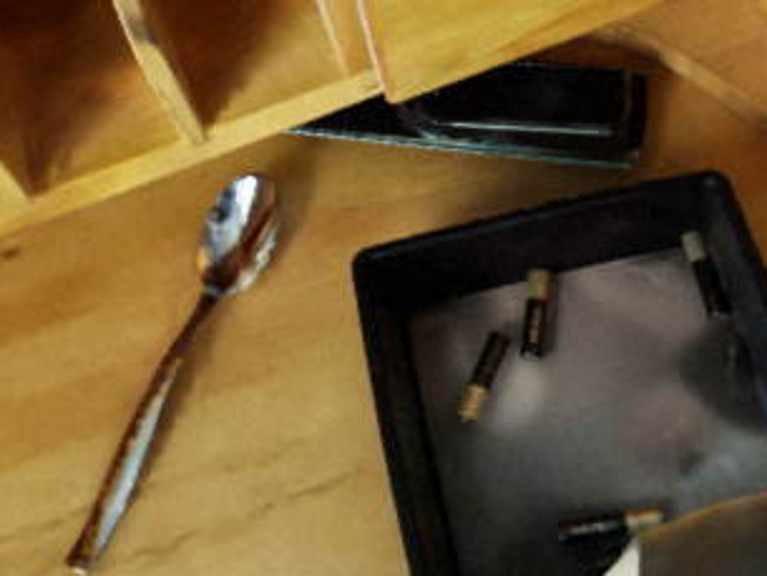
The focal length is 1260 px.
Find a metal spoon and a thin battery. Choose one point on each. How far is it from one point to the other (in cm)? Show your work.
Metal spoon: pixel (245, 207), depth ~ 63.2 cm
Thin battery: pixel (619, 521), depth ~ 52.4 cm
Gap across the image ~ 20.7 cm
Depth gap = 63.2 - 52.4 = 10.8 cm
Distance = sqrt(gap across the image**2 + depth gap**2) = sqrt(20.7**2 + 10.8**2) = 23.3 cm
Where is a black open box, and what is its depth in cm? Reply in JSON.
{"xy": [617, 303], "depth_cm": 58.0}
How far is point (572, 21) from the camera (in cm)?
46.3
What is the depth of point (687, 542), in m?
0.169
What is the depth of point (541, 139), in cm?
60.9
